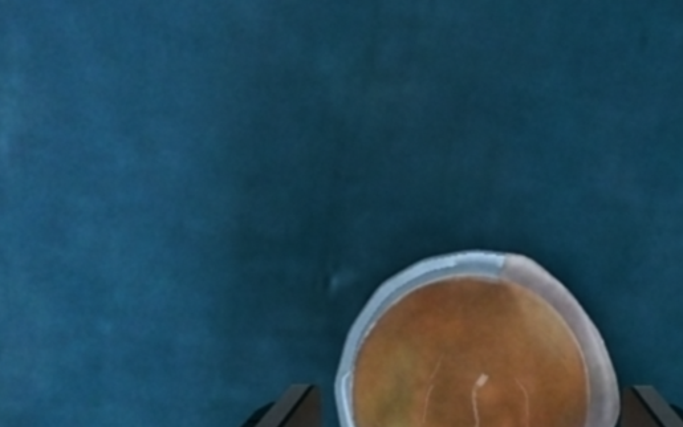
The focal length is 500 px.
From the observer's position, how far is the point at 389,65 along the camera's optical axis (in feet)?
0.55

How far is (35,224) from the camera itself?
0.666 feet

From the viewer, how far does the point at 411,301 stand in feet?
0.48

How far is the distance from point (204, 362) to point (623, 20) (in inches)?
7.17

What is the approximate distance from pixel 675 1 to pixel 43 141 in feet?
0.69

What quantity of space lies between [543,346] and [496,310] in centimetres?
1.6

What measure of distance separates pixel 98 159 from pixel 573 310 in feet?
0.54

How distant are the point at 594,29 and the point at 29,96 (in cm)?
18.3

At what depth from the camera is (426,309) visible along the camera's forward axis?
0.455ft

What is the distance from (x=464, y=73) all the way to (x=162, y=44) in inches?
3.81

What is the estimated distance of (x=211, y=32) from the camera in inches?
7.17

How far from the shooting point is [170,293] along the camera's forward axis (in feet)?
0.63

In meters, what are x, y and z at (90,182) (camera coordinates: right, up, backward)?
(-0.078, 0.008, -0.197)

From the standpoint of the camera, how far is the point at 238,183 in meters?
0.18

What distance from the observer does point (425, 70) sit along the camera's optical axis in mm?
165

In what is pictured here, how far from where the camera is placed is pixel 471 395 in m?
0.12

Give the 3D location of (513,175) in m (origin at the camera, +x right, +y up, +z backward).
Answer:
(0.058, 0.012, -0.159)

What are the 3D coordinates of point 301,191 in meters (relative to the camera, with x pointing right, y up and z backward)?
(-0.010, 0.006, -0.178)
